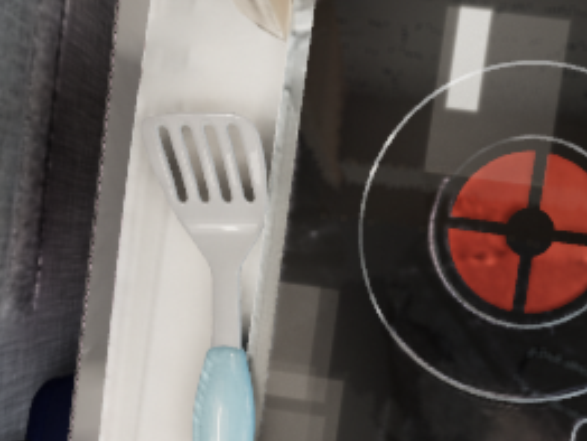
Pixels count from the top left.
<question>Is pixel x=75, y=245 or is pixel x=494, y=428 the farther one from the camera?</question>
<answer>Pixel x=75, y=245</answer>
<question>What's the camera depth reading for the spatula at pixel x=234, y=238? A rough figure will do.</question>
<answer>15 centimeters</answer>
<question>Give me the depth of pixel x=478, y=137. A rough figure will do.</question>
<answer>14 centimeters</answer>
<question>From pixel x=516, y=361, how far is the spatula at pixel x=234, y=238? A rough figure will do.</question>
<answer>10 centimeters</answer>
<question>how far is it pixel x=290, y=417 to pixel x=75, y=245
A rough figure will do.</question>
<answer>18 centimeters</answer>
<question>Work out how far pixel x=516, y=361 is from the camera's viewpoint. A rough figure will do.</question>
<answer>13 centimeters</answer>
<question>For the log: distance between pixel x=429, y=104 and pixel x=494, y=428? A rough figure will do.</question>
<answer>11 centimeters</answer>
